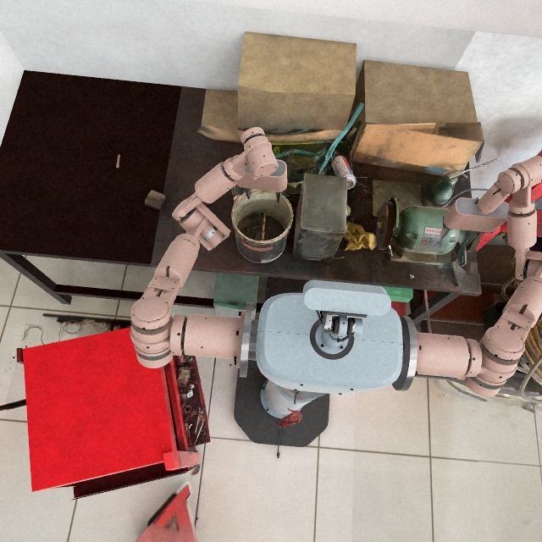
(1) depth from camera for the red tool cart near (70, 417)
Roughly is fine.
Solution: 1.4 m
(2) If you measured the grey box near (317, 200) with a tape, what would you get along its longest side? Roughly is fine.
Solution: 0.3 m
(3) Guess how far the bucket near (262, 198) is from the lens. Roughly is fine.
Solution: 1.6 m
